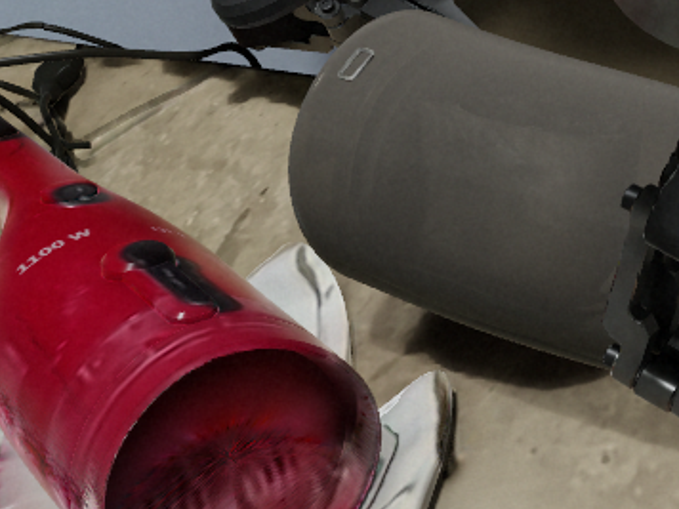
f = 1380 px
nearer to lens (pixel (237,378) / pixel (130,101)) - Pixel (237,378).
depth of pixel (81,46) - 87.1 cm.
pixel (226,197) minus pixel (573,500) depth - 23.2 cm.
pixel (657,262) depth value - 33.4 cm.
